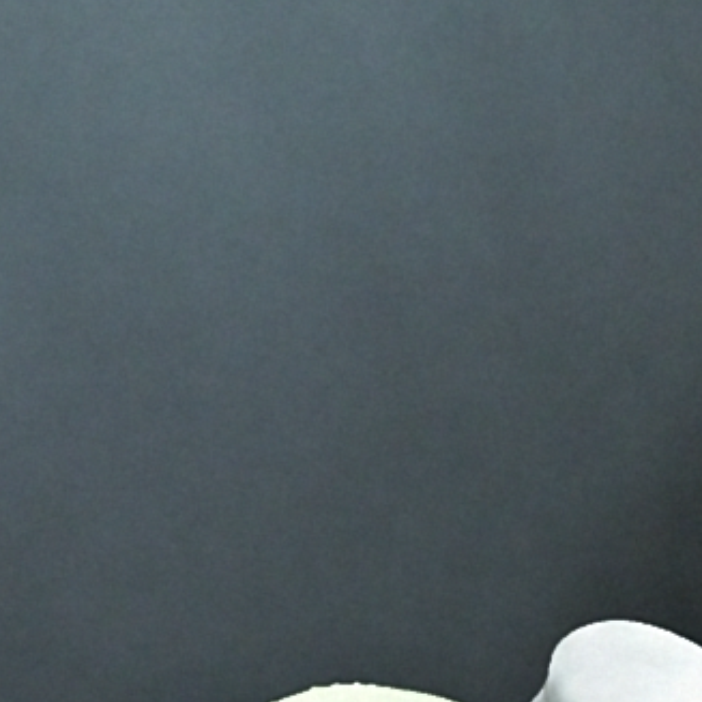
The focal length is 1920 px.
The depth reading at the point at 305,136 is 14.2 centimeters.
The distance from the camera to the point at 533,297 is 14.2 centimeters.
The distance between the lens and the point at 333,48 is 14.1 centimeters.
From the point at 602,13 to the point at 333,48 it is 2.0 centimeters.
